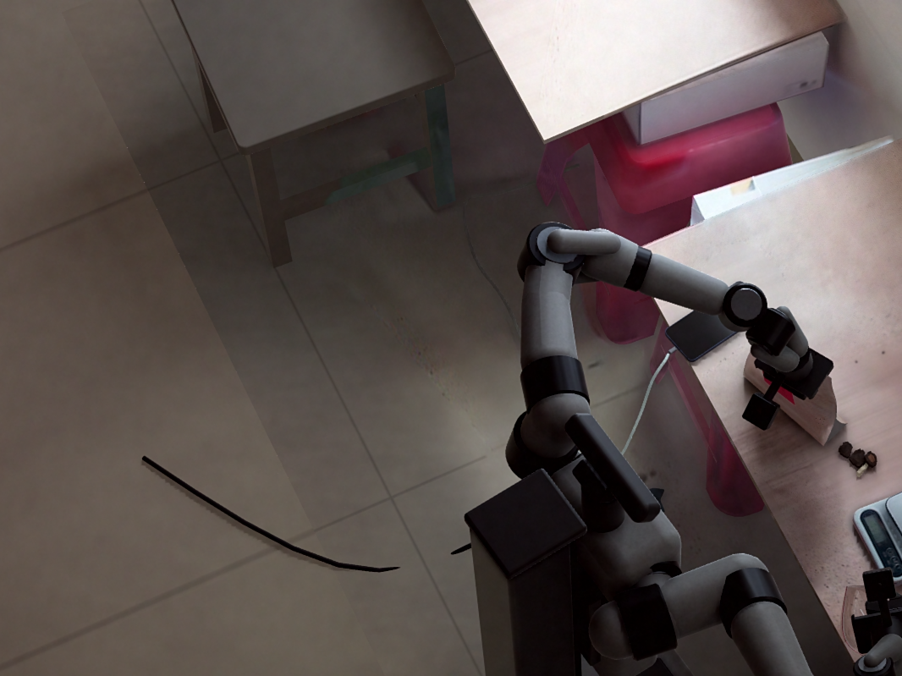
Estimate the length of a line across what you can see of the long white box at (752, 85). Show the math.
True size ≈ 36.3 cm
Endpoints: (631, 133), (828, 56)
Size in pixels = √((828 - 631)² + (133 - 56)²) = 212 px
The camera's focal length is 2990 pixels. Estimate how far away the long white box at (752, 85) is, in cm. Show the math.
Distance = focal length · true size / size in pixels = 2990 · 36.3 / 212 = 512.0 cm
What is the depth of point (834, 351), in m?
4.784
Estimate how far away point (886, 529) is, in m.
4.609
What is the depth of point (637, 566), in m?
4.059
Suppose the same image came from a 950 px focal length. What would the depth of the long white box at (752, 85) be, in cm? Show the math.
Distance = focal length · true size / size in pixels = 950 · 36.3 / 212 = 162.7 cm
